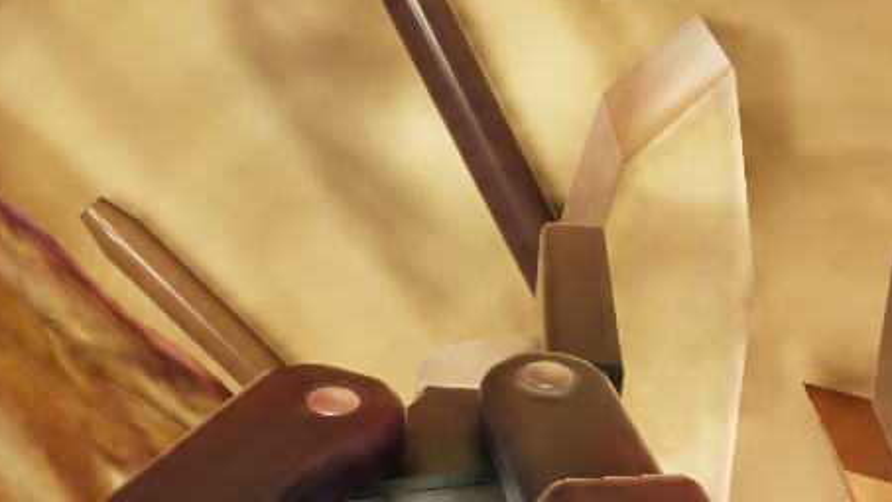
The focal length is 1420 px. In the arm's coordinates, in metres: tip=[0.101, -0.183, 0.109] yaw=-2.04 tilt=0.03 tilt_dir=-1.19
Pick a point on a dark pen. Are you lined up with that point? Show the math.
Dark pen: at (505, 186)
Going straight down, the gripper lands at: (715, 260)
Offset right in the image ≈ -0.027 m
Offset up in the image ≈ 0.001 m
Image right, in the arm's axes = (cos(yaw), sin(yaw)) = (cos(-2.04), sin(-2.04)) = (-0.452, -0.892)
Image up, in the arm's axes = (-sin(yaw), cos(yaw)) = (0.892, -0.452)
Move = offset right × image right + offset up × image up = -0.027 × (-0.452, -0.892) + 0.001 × (0.892, -0.452) = (0.013, 0.024) m
Goal = tip + move = (0.101, -0.183) + (0.013, 0.024) = (0.114, -0.159) m
Distance to move = √(0.013² + 0.024²) = 0.027 m
Lined up (within 0.02 m)? 0.027 ≥ 0.02, so no
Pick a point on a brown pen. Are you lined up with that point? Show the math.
Brown pen: at (160, 284)
Going straight down, the gripper lands at: (715, 260)
Offset right in the image ≈ -0.078 m
Offset up in the image ≈ -0.018 m
Image right, in the arm's axes = (cos(yaw), sin(yaw)) = (cos(-2.04), sin(-2.04)) = (-0.452, -0.892)
Image up, in the arm's axes = (-sin(yaw), cos(yaw)) = (0.892, -0.452)
Move = offset right × image right + offset up × image up = -0.078 × (-0.452, -0.892) + (-0.018) × (0.892, -0.452) = (0.019, 0.078) m
Goal = tip + move = (0.101, -0.183) + (0.019, 0.078) = (0.120, -0.105) m
Distance to move = √(0.019² + 0.078²) = 0.080 m
Lined up (within 0.02 m)? 0.080 ≥ 0.02, so no
